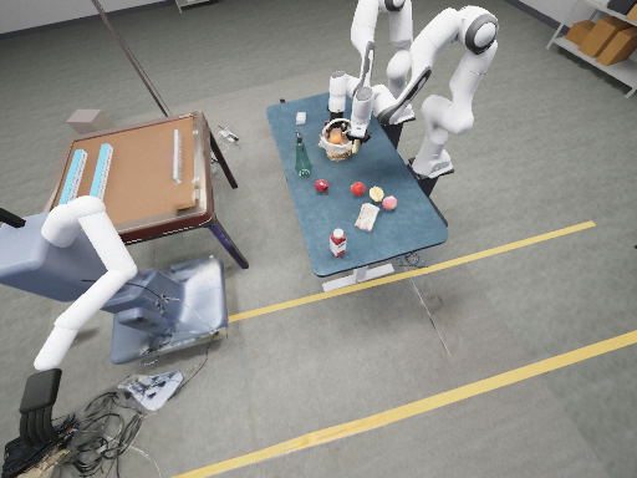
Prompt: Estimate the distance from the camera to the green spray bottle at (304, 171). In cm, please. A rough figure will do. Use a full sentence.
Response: The camera sees the green spray bottle at (304, 171) at a depth of 146 cm.

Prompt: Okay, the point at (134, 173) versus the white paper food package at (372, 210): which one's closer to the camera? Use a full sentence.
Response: Of the point at (134, 173) and the white paper food package at (372, 210), nearest the camera position is the white paper food package at (372, 210).

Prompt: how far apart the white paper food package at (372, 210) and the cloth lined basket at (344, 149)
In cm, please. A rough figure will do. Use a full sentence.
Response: Measured in 3D, the distance from the white paper food package at (372, 210) to the cloth lined basket at (344, 149) is 41 cm.

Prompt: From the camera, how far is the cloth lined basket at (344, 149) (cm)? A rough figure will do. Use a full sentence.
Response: The picture puts the cloth lined basket at (344, 149) at a depth of 147 cm.

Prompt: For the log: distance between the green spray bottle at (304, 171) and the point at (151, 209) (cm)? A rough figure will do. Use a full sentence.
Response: The direct distance between the green spray bottle at (304, 171) and the point at (151, 209) works out to 91 cm.

